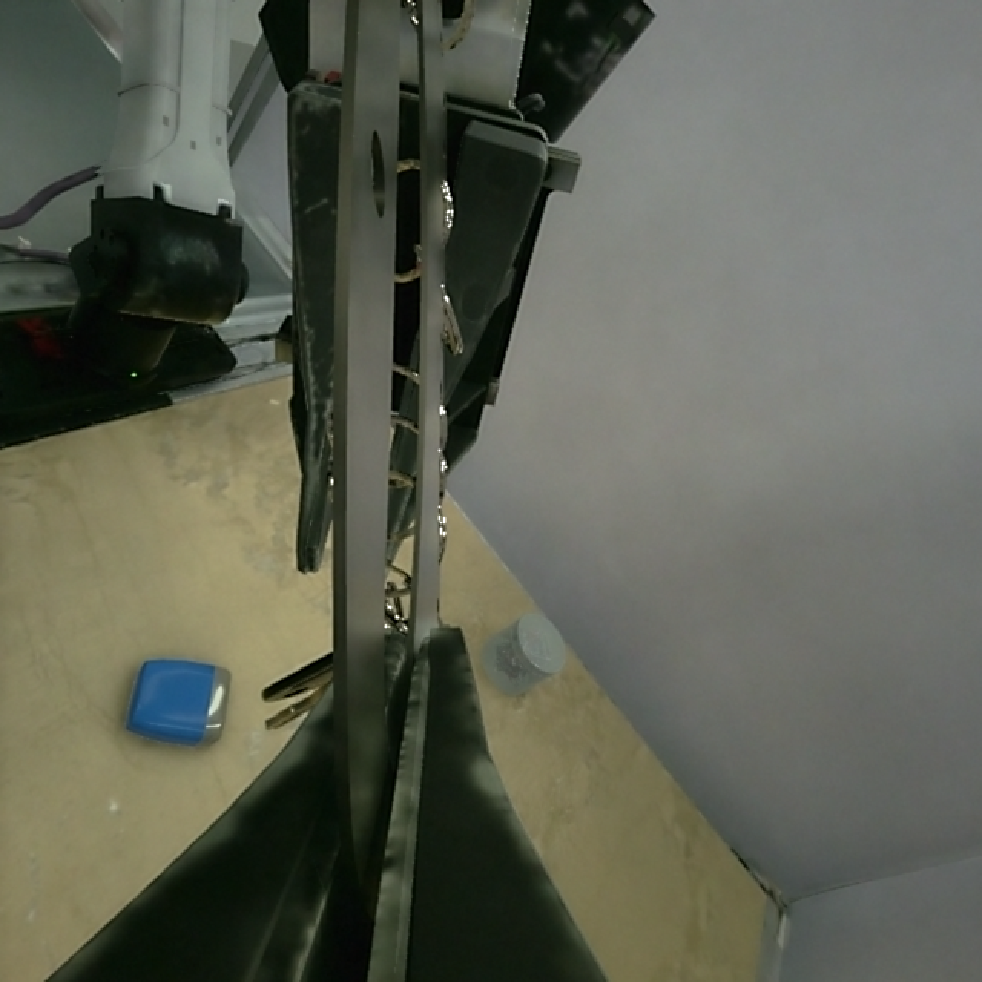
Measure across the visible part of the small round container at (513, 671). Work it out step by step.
Physical size ≈ 5.6 cm
Edge pixels: (492, 636), (524, 691)
Apparent size = √((524 − 492)² + (691 − 636)²) = 64 px
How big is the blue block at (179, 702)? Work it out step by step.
Physical size ≈ 5.3 cm
Edge pixels: (132, 694), (226, 710)
Apparent size = √((226 − 132)² + (710 − 694)²) = 95 px
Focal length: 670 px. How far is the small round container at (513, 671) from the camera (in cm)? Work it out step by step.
Distance = focal length × physical size ÷ apparent size = 670 × 5.6 ÷ 64 = 58.6 cm
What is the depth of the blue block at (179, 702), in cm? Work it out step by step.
Distance = focal length × physical size ÷ apparent size = 670 × 5.3 ÷ 95 = 37.4 cm
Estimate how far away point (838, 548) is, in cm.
59.2
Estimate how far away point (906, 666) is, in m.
0.596
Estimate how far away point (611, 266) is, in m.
0.610
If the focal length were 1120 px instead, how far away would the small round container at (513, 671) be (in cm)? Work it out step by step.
Distance = focal length × physical size ÷ apparent size = 1120 × 5.6 ÷ 64 = 98.0 cm
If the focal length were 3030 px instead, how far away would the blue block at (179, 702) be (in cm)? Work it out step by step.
Distance = focal length × physical size ÷ apparent size = 3030 × 5.3 ÷ 95 = 169.0 cm
